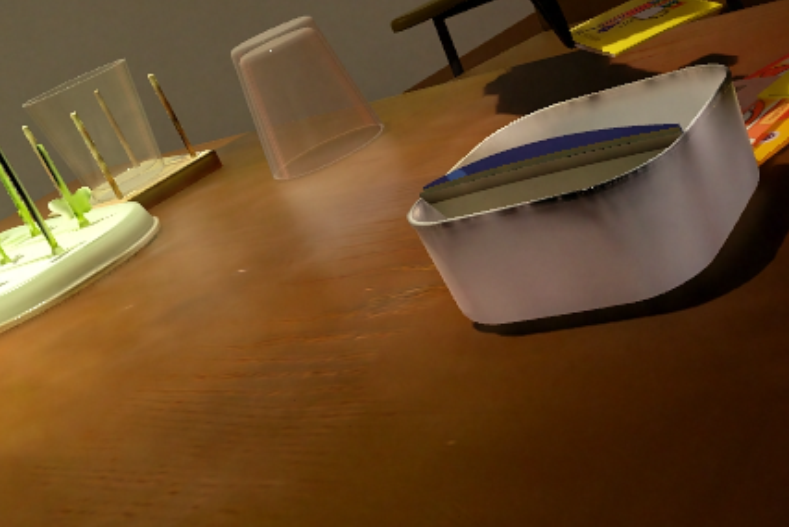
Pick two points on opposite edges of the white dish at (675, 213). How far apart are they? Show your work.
Real size ≈ 13.8 cm
Opposite edges: (427, 250), (755, 158)
Apparent size = √((755 − 427)² + (250 − 158)²) = 341 px
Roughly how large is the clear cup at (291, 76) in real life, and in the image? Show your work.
Real size ≈ 11.6 cm
Opposite edges: (268, 29), (334, 162)
Apparent size = √((334 − 268)² + (162 − 29)²) = 148 px
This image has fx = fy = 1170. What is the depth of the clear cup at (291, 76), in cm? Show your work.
Depth = focal length × real size / apparent size = 1170 × 11.6 / 148 = 91.7 cm
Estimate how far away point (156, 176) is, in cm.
105.2
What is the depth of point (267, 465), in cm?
44.1
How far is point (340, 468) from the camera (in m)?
0.413
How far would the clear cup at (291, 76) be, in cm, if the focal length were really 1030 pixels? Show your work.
Depth = focal length × real size / apparent size = 1030 × 11.6 / 148 = 80.7 cm
